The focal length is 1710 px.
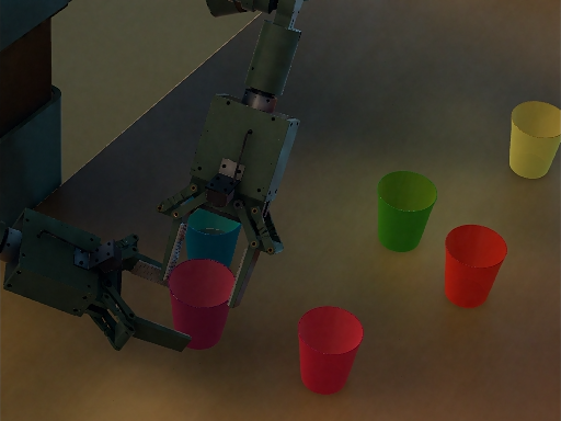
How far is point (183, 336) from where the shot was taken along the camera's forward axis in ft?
6.239

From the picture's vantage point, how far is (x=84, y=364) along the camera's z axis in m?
2.022

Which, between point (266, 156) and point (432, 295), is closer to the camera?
point (266, 156)

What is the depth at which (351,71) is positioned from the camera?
97.38 inches

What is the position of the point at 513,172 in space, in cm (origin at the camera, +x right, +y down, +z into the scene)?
(31.8, -5.2, 234.0)

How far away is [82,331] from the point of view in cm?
206.0

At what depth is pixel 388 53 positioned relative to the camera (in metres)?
2.513

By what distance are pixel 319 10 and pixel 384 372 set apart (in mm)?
724

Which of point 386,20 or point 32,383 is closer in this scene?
point 32,383

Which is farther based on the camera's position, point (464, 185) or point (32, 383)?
point (464, 185)

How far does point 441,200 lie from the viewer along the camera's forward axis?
2.286m

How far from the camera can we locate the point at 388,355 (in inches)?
81.58

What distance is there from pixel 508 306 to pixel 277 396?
33.7 centimetres

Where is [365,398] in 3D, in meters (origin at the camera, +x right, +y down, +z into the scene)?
(0.100, 0.222, 2.019)

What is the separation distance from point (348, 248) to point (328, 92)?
31.6 cm

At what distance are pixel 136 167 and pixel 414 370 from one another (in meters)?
0.488

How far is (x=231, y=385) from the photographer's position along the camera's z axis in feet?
6.618
